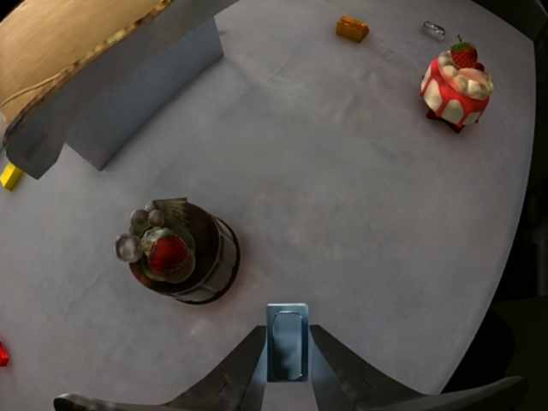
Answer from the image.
gap between jaw tips and the chocolate cake @ (196, 271)?
A: 11 millimeters
B: 19 millimeters
C: 54 millimeters
D: 32 millimeters
Answer:
C
What translation of the gripper, in its own frame, lands the fingertips on the silver toy brick @ (435, 30)?
A: 210 millimeters right, 259 millimeters down, 201 millimeters forward
B: 210 millimeters left, 259 millimeters up, 201 millimeters forward
C: 210 millimeters left, 259 millimeters down, 201 millimeters forward
D: 210 millimeters right, 259 millimeters up, 201 millimeters forward
Answer:
D
How far the fingers are from the orange toy block @ (350, 27)?
A: 144 millimeters
B: 307 millimeters
Answer:
B
Along the gripper's forward direction, how far do the fingertips have left to the strawberry cake @ (447, 95)?
A: 101 millimeters
B: 150 millimeters
C: 223 millimeters
Answer:
A
What's the horizontal offset of the strawberry cake @ (447, 95) from the tool tip in this view?
A: 140 millimeters right
B: 140 millimeters left
Answer:
A
In the image seen by the wrist camera, must the arm shift upward or downward to aim at the strawberry cake @ (447, 95)?
A: down
B: up
Answer:
B
